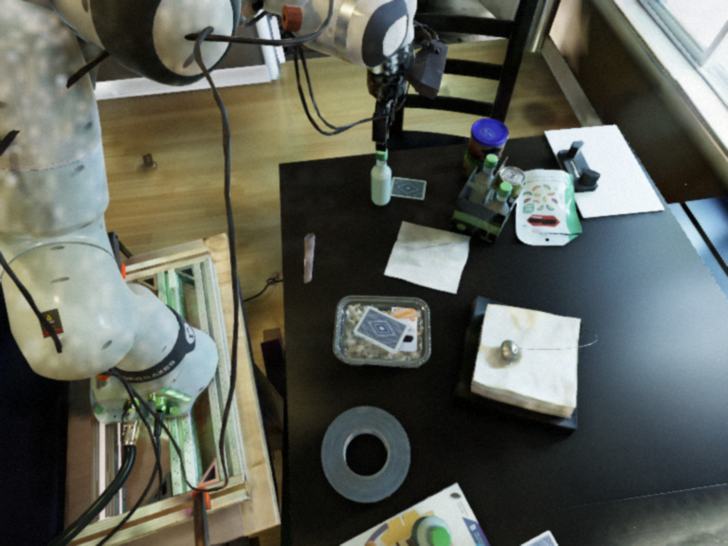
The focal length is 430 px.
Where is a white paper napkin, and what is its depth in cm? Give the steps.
Pixel: (424, 251)
Endpoints: (393, 248), (464, 265)
Span in the image = sqrt((464 - 393)^2 + (265 - 248)^2) = 73 px
Physical span ≈ 16.7 cm
Distance = focal length * physical span / span in the image = 430 * 16.7 / 73 = 98.4 cm
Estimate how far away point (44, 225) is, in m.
0.370
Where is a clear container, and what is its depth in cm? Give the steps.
Pixel: (408, 352)
Endpoints: (338, 331), (427, 331)
Span in the image = 427 - 338 = 89 px
Physical span ≈ 17.2 cm
Distance = focal length * physical span / span in the image = 430 * 17.2 / 89 = 83.1 cm
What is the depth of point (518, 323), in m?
0.806
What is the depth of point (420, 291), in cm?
94.4
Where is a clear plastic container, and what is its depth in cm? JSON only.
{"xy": [428, 351], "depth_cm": 80.1}
